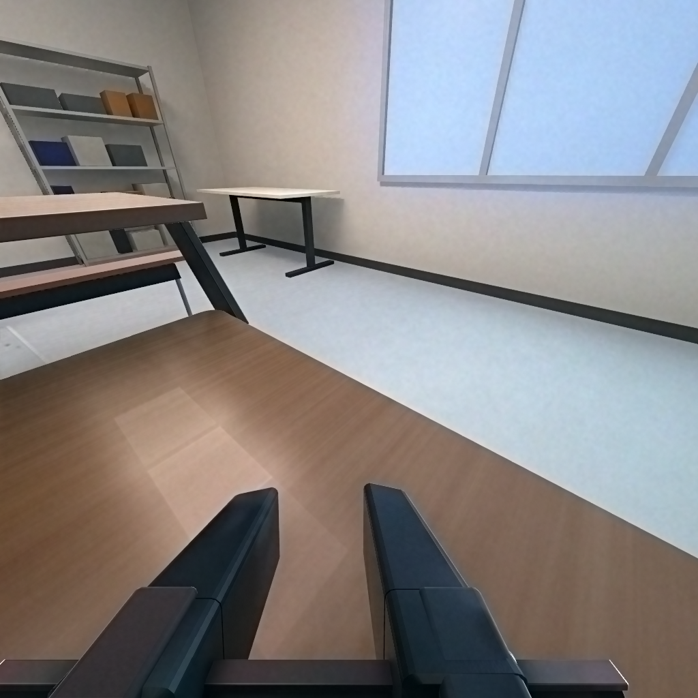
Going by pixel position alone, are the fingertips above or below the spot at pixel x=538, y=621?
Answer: above
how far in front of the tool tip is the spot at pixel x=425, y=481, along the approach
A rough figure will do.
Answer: 8 centimetres
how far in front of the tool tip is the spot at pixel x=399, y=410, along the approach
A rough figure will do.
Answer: 13 centimetres
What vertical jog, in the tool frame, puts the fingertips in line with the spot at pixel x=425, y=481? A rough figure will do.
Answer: down 3 centimetres
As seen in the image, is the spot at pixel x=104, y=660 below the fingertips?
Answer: yes
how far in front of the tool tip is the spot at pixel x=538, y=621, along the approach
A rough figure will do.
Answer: 3 centimetres
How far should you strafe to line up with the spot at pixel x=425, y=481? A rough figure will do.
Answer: right 5 centimetres
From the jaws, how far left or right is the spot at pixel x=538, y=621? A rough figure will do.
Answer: right 8 centimetres
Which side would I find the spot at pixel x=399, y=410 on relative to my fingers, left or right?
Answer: right
